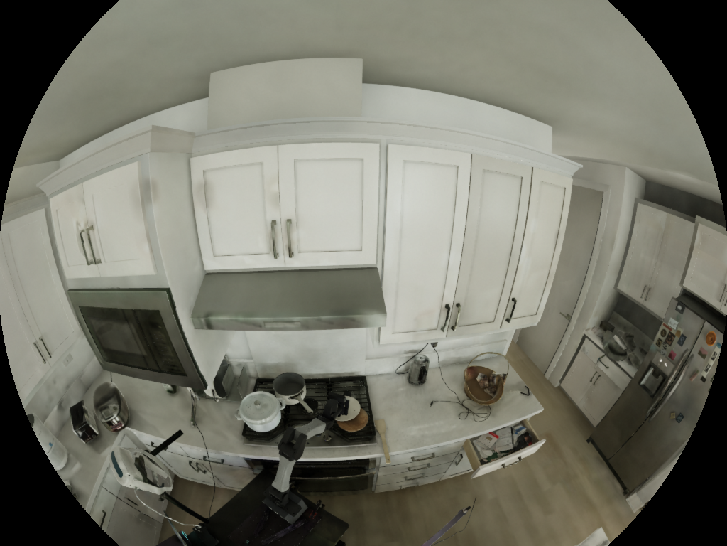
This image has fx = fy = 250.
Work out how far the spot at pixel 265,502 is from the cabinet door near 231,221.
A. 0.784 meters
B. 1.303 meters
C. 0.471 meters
B.

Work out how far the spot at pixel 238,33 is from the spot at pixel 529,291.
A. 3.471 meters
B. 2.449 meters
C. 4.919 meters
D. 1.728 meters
D.

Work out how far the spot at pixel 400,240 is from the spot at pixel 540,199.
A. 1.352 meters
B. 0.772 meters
B.

